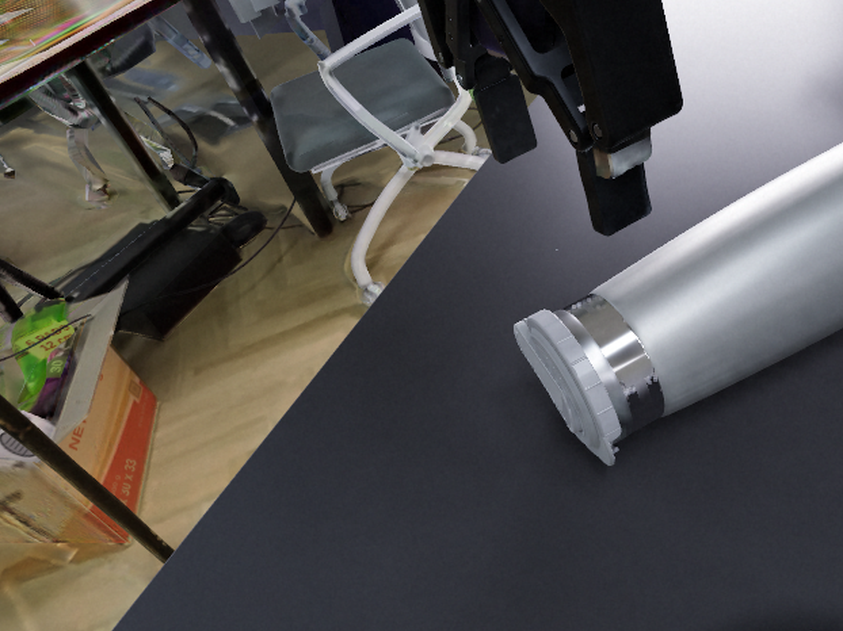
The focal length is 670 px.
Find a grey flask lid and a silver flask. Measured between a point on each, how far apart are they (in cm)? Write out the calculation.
Grey flask lid: pixel (553, 363), depth ≈ 34.5 cm
Silver flask: pixel (821, 259), depth ≈ 34.7 cm
Offset in the image plane ≈ 14.9 cm
Depth offset = 34.7 − 34.5 = 0.2 cm
Straight-line distance = √(offset in the image plane² + depth offset²) = √(14.9² + 0.2²) = 14.9 cm
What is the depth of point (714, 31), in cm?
75.1
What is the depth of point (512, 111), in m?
0.312
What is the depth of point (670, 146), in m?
0.603
